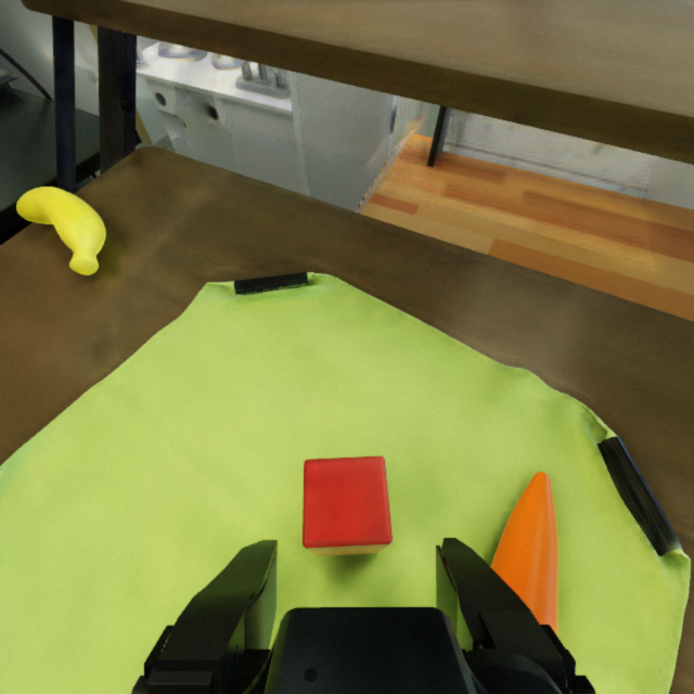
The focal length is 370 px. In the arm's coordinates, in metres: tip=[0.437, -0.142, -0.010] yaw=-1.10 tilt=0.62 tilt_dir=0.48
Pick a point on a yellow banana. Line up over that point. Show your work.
Yellow banana: pixel (82, 221)
Where the gripper would land: (354, 567)
Gap right in the picture ≈ -0.185 m
Gap up in the picture ≈ 0.205 m
Picture right, in the arm's axes = (cos(yaw), sin(yaw)) = (cos(-1.10), sin(-1.10)) = (0.454, -0.891)
Picture up, in the arm's axes = (-sin(yaw), cos(yaw)) = (0.891, 0.454)
Move = gap right × picture right + gap up × picture up = -0.185 × (0.454, -0.891) + 0.205 × (0.891, 0.454) = (0.099, 0.258) m
Target = tip + move = (0.437, -0.142) + (0.099, 0.258) = (0.536, 0.116) m
Distance to move = √(0.099² + 0.258²) = 0.276 m
Lined up before the move (within 0.02 m)? 0.276 ≥ 0.02, so no
